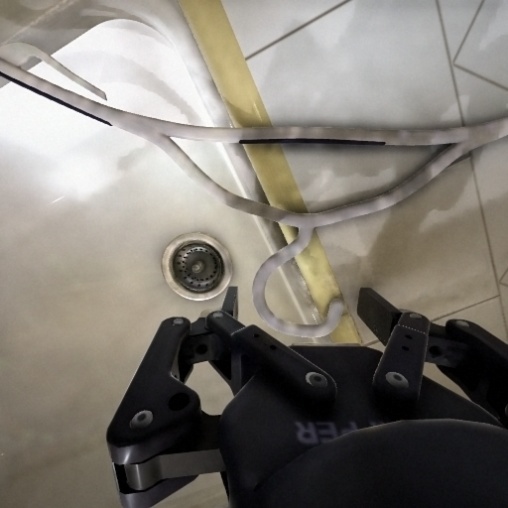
end effector lateral offset to the sink drain strainer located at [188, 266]: 14 cm to the left
gap fingertips point [251, 161]: 10 cm
fingertip centering move for point [82, 123]: 21 cm to the left, 14 cm up
gripper lateral delta to point [16, 255]: 40 cm to the left
TCP approach distance point [82, 123]: 10 cm
